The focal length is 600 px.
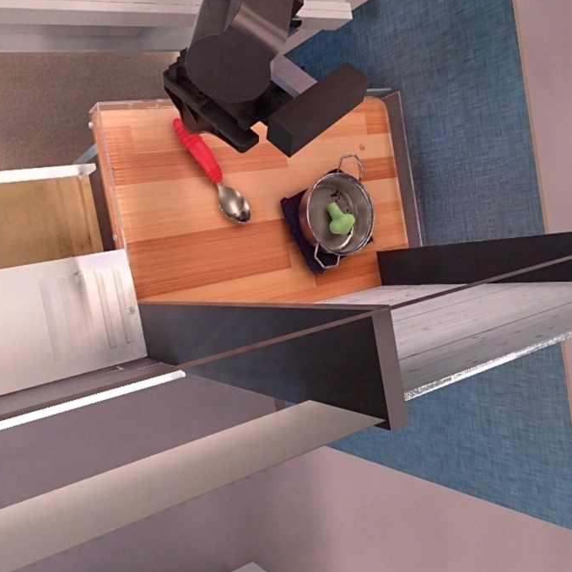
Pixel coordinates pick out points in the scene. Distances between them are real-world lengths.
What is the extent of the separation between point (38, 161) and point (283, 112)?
2.487 feet

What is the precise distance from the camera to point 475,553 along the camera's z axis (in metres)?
1.61

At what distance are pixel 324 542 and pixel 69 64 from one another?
112.3cm

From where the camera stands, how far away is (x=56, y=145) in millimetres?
1077

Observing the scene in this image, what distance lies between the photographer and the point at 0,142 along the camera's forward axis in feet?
3.38

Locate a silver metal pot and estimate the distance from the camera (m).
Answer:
(323,236), 0.733 m

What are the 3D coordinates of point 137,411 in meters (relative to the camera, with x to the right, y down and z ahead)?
(-0.282, 0.238, 1.146)

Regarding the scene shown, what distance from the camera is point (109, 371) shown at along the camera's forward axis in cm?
57.5

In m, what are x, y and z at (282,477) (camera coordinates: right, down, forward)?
(-0.008, 0.415, 1.308)

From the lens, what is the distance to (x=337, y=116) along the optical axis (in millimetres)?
476

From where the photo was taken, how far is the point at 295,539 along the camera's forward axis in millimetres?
1323

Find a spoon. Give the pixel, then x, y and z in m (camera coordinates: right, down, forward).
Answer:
(240, 206), at (-0.051, -0.091, 0.685)

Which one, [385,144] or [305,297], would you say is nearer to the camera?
[305,297]

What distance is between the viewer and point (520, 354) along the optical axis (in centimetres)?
34.9

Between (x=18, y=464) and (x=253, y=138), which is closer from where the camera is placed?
(x=253, y=138)

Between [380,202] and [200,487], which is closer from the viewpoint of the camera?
[200,487]

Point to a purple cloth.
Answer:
(291, 206)

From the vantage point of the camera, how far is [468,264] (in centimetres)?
65.9

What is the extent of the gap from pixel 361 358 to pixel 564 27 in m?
1.95

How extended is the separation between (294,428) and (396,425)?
0.05 m
